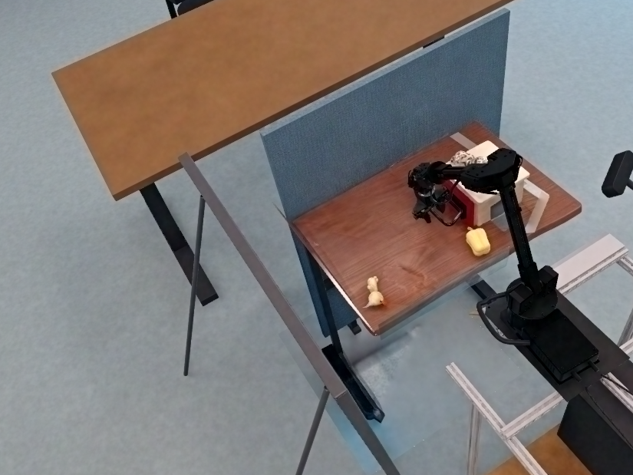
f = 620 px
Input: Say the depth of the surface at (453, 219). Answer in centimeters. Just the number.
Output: 147
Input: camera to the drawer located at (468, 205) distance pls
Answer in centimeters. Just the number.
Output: 145
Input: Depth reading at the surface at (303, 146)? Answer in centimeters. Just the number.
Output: 146
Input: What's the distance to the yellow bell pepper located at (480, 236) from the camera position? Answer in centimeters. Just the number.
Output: 143
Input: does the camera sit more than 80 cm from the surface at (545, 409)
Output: yes
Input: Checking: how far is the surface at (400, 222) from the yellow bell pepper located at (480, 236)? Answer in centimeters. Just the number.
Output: 21
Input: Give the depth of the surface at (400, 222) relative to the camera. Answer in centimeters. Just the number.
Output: 155
